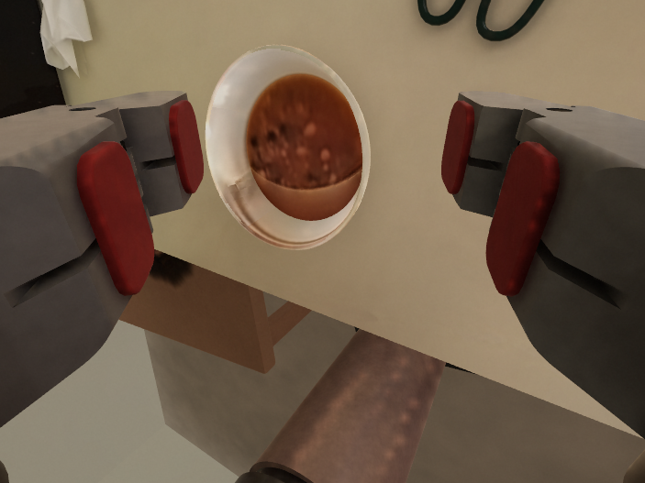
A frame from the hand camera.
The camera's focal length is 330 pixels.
* **pixel <375, 350> depth value:** 480 millimeters
* **distance from the white bowl located at <277, 115> to pixel <21, 84>:** 464 millimeters
* **farther from lens, the dark green handled scissors located at <539, 2> or the white bowl located at <277, 115>:** The white bowl
* **lens-to-pixel <269, 99> distance:** 271 millimeters
* **camera-to-pixel <166, 134> distance:** 103 millimeters
* **point-to-point distance pixel <269, 99>–the dark green handled scissors located at <539, 2>:** 190 millimeters
* **relative depth pixel <21, 84> wrt pixel <274, 148>:** 190 millimeters
* **pixel <151, 174> camera distance:** 105 millimeters
